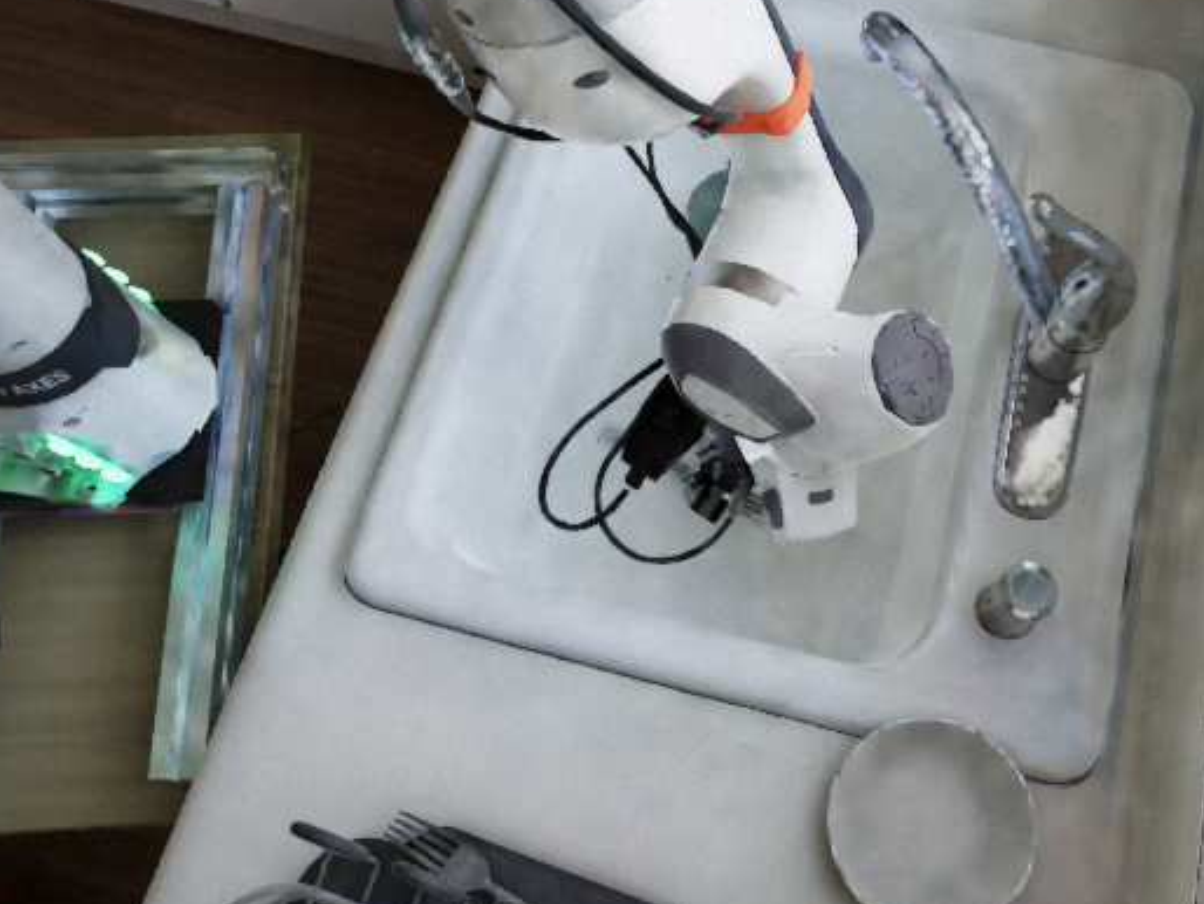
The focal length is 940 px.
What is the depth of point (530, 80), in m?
0.38
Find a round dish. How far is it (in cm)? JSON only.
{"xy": [933, 820], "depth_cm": 63.9}
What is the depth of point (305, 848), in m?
0.63
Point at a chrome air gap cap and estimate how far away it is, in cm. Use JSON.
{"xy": [1008, 598], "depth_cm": 62.7}
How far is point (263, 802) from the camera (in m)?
0.64
